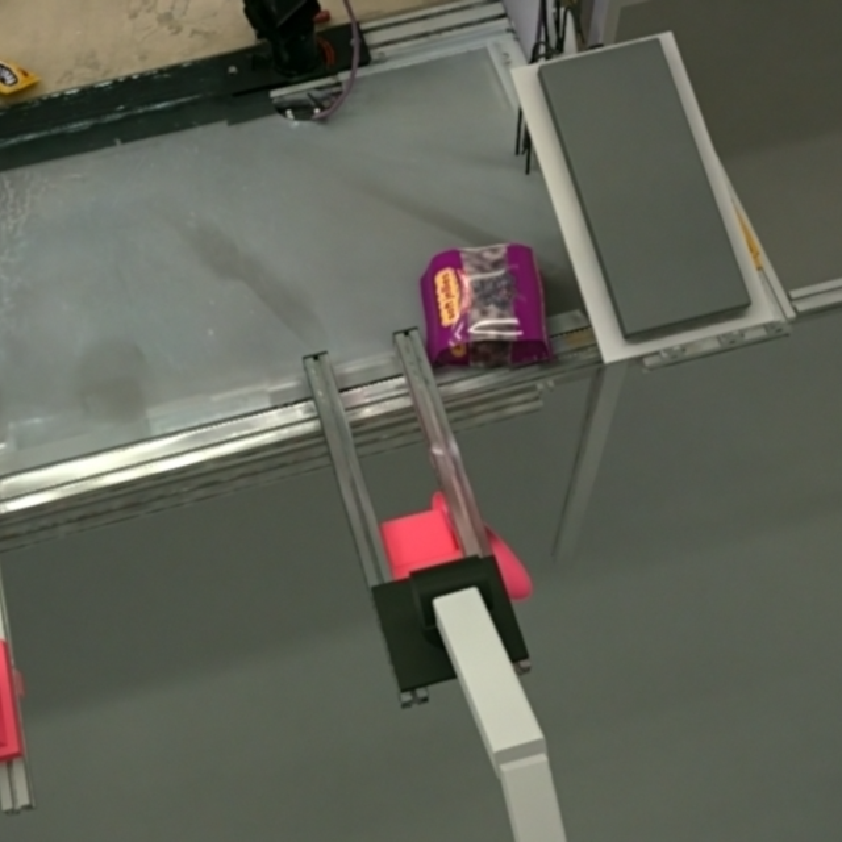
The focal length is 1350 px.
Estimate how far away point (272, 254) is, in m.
1.700
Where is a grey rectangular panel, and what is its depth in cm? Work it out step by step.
Location: (667, 220)
Opposite edges: (599, 51), (688, 324)
Span in pixels = sqrt((688 - 599)**2 + (324 - 51)**2) = 287 px
Real span ~ 28.9 cm
Distance from the camera = focal length * real span / span in pixels = 1350 * 28.9 / 287 = 135.9 cm
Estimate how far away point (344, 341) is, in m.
1.636
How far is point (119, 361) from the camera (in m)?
1.641
